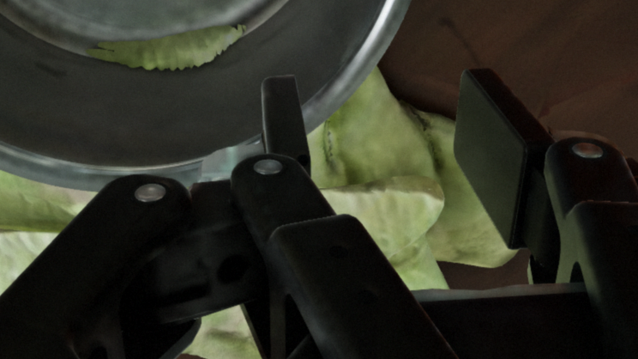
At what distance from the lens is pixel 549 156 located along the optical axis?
12.9 cm

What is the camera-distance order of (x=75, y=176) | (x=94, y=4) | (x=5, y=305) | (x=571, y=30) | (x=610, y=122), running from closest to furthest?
(x=5, y=305), (x=75, y=176), (x=94, y=4), (x=571, y=30), (x=610, y=122)

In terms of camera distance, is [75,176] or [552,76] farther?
[552,76]

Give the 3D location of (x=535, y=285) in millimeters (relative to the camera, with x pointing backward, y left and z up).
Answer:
(-105, -28, -14)

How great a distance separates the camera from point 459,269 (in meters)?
0.411

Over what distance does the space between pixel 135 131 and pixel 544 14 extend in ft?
0.573

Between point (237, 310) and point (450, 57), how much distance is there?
0.143 metres

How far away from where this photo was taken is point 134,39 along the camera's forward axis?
0.910 ft

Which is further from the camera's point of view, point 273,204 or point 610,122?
point 610,122

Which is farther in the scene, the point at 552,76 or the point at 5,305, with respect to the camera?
the point at 552,76

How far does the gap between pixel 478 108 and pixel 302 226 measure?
0.227 feet

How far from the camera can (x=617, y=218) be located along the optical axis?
0.341 ft

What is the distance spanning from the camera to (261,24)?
0.892ft

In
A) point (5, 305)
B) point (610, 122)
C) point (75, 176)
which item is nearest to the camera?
point (5, 305)

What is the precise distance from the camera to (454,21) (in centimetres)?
31.7

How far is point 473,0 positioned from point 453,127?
2.22 inches

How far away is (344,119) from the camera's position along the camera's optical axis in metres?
0.314

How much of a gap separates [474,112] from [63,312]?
0.317 feet

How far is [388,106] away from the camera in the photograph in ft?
1.068

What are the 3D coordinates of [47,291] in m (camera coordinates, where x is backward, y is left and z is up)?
(-0.097, 0.034, -0.014)

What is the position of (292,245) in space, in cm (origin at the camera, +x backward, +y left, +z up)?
(-9.9, 0.3, -0.8)

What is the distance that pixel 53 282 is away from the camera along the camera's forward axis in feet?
0.324

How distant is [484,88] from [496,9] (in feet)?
0.558
